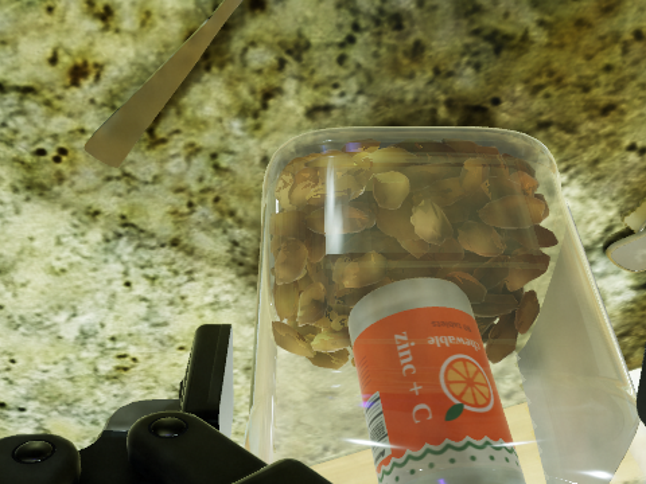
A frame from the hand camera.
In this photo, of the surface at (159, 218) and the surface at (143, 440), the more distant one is the surface at (159, 218).
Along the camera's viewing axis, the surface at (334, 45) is two hundred sixty-eight millimetres out.
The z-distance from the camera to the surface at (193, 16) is two hundred sixty millimetres.
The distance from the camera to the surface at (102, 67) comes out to two hundred seventy-three millimetres.
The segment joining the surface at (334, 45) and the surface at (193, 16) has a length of fifty millimetres.
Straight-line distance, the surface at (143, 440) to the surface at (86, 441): three hundred seventy-seven millimetres.
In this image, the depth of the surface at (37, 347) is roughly three hundred eighty-nine millimetres.
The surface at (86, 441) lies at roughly four hundred fifty-four millimetres from the camera.
